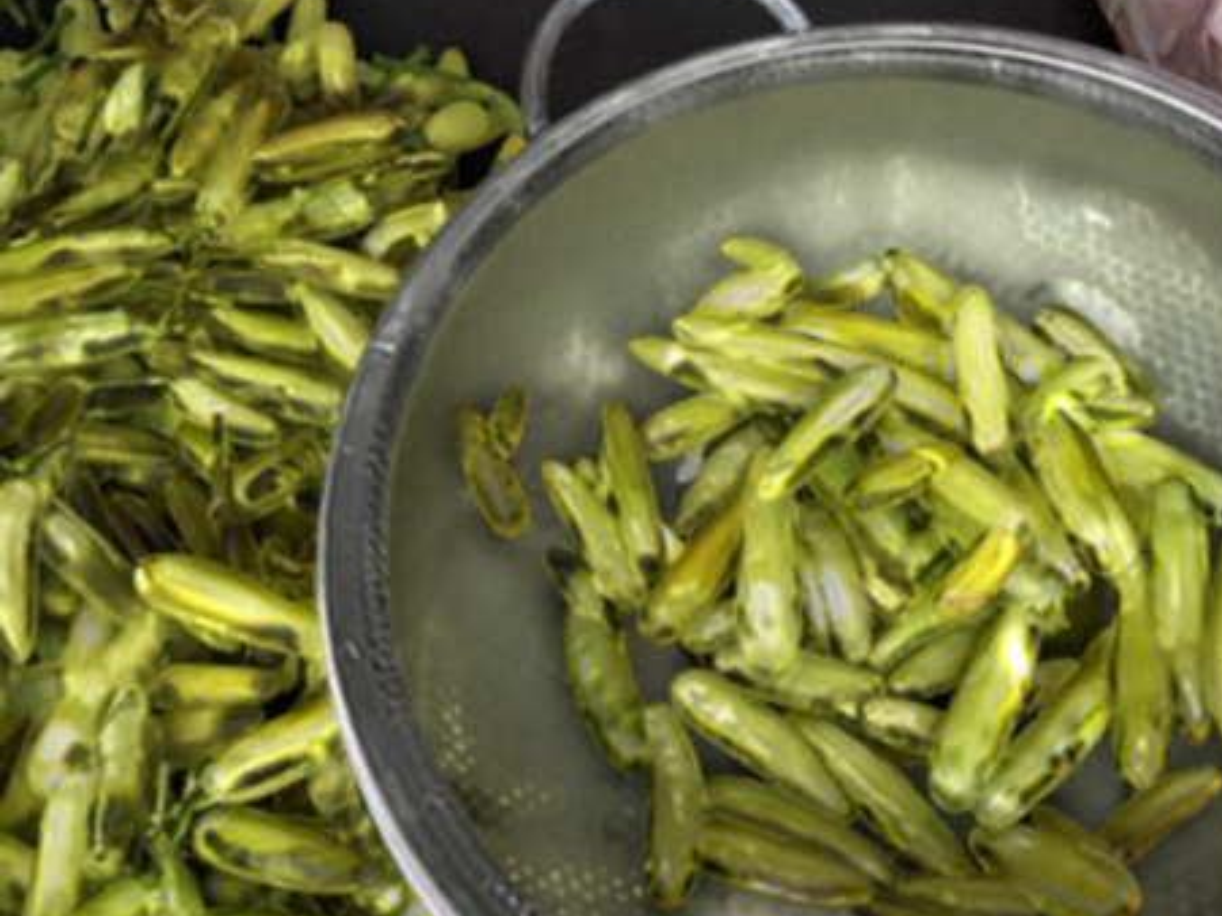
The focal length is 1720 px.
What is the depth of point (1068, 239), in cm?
42.5
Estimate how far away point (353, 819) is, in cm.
35.5
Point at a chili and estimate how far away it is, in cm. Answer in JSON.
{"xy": [979, 700], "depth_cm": 37.4}
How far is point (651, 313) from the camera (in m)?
0.423
